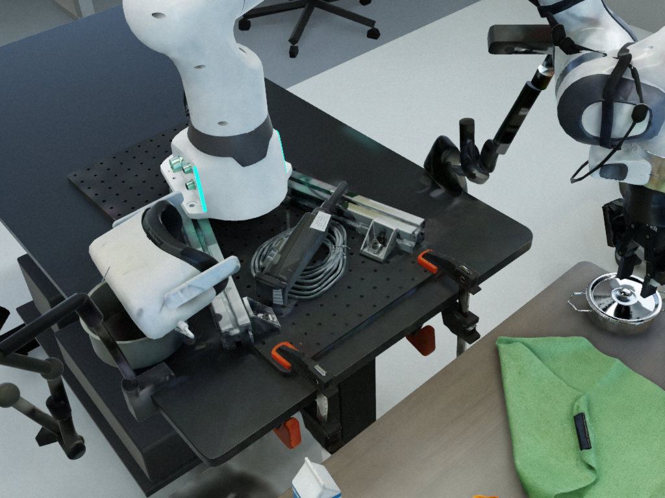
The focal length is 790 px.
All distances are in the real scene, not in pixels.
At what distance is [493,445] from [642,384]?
215mm

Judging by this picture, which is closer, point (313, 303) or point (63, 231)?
point (313, 303)

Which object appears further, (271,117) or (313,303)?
(271,117)

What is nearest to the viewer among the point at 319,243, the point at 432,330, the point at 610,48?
the point at 610,48

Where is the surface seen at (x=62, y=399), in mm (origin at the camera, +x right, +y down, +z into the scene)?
(-287, 160, 845)

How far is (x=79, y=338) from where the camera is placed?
171.6cm

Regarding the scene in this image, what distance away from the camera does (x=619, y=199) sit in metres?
1.036

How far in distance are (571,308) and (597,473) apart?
0.275m

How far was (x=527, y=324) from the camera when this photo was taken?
3.580 feet

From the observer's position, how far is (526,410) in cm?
97.1

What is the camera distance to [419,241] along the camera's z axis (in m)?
1.174

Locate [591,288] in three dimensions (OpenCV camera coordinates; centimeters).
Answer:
(35.7, 5.4, 109.4)

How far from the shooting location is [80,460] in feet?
5.958

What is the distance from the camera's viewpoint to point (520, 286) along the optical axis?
2186mm

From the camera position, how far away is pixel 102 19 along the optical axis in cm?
184.4

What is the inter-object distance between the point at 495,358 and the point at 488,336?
0.131 ft

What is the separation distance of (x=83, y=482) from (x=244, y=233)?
2.910 ft
